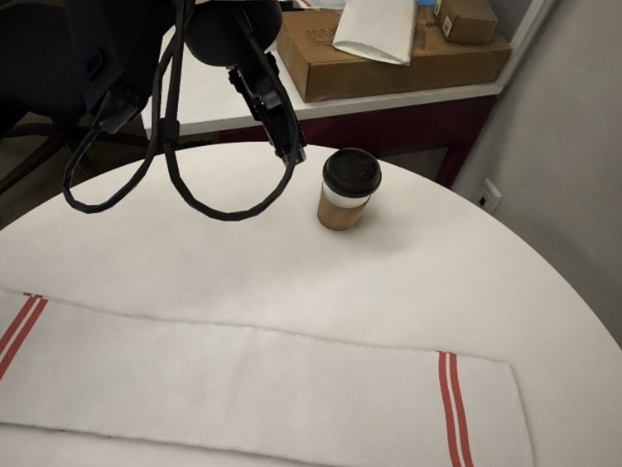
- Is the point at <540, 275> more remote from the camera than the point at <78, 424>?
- Yes
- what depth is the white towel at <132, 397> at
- About 44.6 centimeters
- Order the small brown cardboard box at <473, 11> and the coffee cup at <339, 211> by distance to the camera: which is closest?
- The coffee cup
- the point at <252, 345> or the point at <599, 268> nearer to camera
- The point at <252, 345>
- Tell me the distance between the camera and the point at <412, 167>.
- About 137.9 centimeters
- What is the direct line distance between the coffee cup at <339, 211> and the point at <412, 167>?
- About 87.5 centimeters
